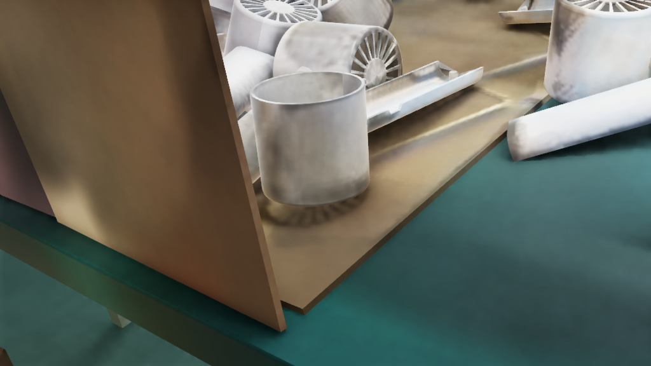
(1) I'd like the distance from the camera to the white housing seen at (310, 125).
(1) 25 cm
(2) 44 cm
Solution: (2)
(2) depth of the surface at (43, 60)
(1) 44 cm
(2) 82 cm
Solution: (1)
(3) Which is closer: the surface at (548, 217), the surface at (8, 208)?
(1) the surface at (8, 208)
(2) the surface at (548, 217)
Solution: (2)
(4) Find the real distance, not the image one, between the surface at (8, 208) and the white housing seen at (310, 125).
(1) 5 cm
(2) 23 cm
(3) 2 cm
(4) 11 cm
Solution: (2)
(5) Is the surface at (308, 223) farther from the camera than the surface at (210, 54), or is it the other way around?
(1) the surface at (308, 223)
(2) the surface at (210, 54)
Solution: (1)
(6) What's the depth of the surface at (200, 225) in this frame?
(1) 17 cm
(2) 27 cm
(3) 41 cm
(4) 63 cm
Solution: (3)
